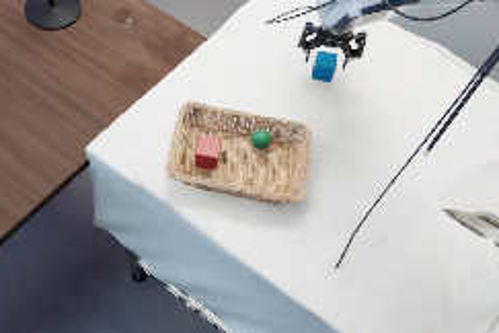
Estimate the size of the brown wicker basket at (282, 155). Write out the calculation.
Physical span ≈ 30.0 cm
Edge pixels: (170, 139), (309, 168)
Apparent span = √((309 − 170)² + (168 − 139)²) = 142 px
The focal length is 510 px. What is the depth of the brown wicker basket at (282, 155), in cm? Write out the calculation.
Depth = focal length × physical span / apparent span = 510 × 30.0 / 142 = 107.7 cm
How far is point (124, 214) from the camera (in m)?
1.26
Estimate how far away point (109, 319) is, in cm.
174.1
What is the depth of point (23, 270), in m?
1.80
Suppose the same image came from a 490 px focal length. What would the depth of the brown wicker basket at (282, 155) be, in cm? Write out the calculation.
Depth = focal length × physical span / apparent span = 490 × 30.0 / 142 = 103.5 cm
